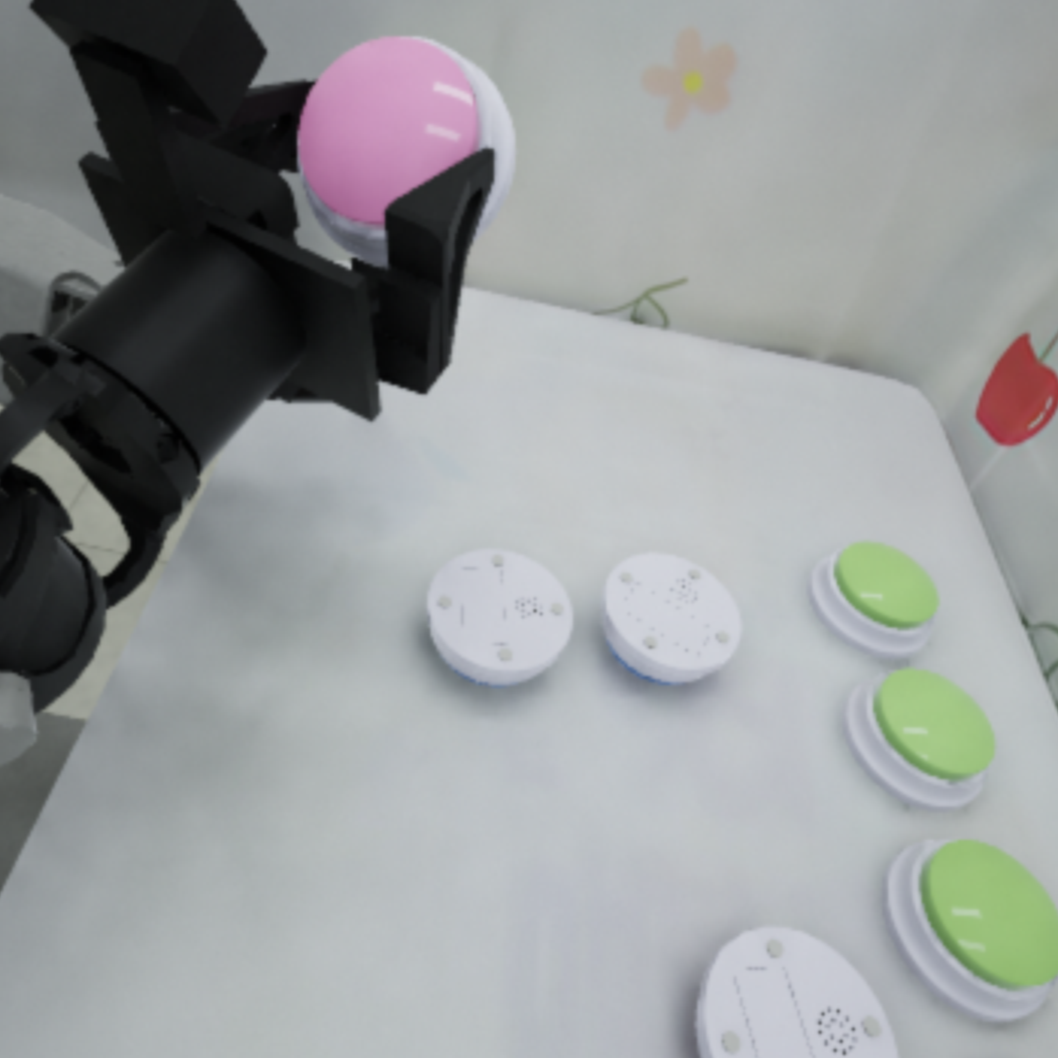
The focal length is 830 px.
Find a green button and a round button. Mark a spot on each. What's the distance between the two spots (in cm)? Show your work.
Green button: at (977, 929), depth: about 41.3 cm
Round button: at (768, 989), depth: about 37.4 cm
Offset in the image plane: about 11.7 cm
Depth offset = 41.3 - 37.4 = 3.9 cm
Straight-line distance = sqrt(offset in the image plane^2 + depth offset^2) = sqrt(11.7^2 + 3.9^2) = 12.3 cm
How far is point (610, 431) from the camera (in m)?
0.693
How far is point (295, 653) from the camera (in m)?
0.498
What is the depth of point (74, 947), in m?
0.376
